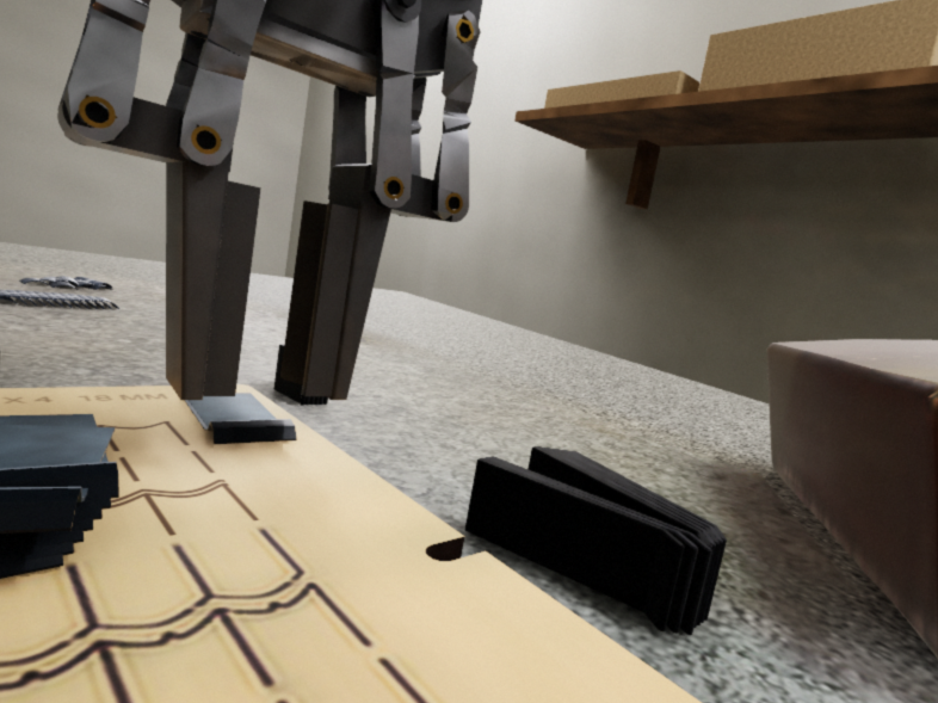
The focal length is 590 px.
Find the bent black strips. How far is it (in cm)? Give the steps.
Location: (528, 520)
Opposite edges: (474, 482), (675, 586)
Apparent span = sqrt((675 - 474)^2 + (586 - 482)^2) = 226 px
Actual span: about 6.7 cm
Distance = focal length * actual span / apparent span = 590 * 6.7 / 226 = 17.5 cm
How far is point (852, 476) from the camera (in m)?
0.21
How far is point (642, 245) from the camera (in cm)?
126.3
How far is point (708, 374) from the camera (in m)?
1.14
